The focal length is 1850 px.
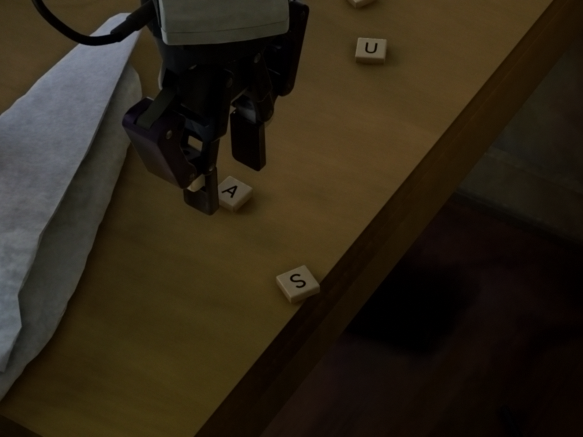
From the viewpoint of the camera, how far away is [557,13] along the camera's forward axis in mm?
1260

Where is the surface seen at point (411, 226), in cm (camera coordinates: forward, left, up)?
(121.6, -7.9, -0.5)

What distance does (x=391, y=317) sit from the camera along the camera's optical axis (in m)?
1.983

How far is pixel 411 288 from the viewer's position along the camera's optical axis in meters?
2.011

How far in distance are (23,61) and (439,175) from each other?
0.283 meters

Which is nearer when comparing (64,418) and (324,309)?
(64,418)

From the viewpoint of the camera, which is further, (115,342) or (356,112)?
(356,112)

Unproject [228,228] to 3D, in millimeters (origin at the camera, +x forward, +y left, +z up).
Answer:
(1103, 37, -6)

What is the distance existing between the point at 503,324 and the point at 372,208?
3.052 feet

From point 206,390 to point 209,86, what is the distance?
6.58 inches

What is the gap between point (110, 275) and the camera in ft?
3.539

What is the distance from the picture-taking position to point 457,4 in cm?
124.0

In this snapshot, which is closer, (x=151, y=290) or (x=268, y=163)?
(x=151, y=290)

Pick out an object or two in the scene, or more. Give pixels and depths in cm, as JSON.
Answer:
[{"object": "letter tile", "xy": [233, 197], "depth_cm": 111.1}]

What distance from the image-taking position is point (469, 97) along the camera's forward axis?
46.32 inches

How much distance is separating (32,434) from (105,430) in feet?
0.133

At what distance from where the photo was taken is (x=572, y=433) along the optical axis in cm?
191.1

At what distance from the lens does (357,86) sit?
118.7cm
